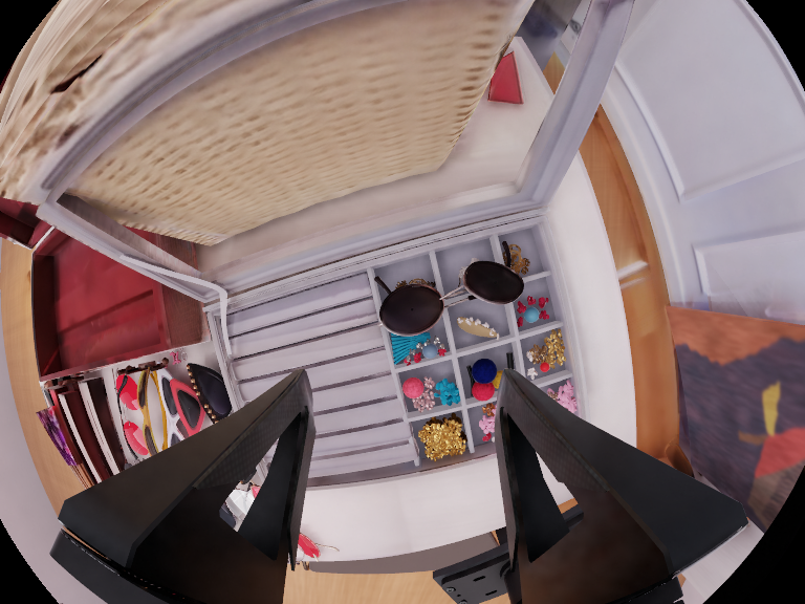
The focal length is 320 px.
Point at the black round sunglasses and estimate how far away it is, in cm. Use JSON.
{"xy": [428, 303], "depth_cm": 24.0}
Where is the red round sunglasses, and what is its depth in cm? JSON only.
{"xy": [128, 398], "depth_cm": 29.1}
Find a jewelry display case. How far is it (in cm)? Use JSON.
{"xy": [341, 162], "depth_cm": 15.8}
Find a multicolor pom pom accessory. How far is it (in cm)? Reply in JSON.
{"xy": [478, 373], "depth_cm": 25.2}
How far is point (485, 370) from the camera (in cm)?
24.9
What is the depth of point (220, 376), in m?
0.276
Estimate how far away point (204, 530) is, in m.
0.038
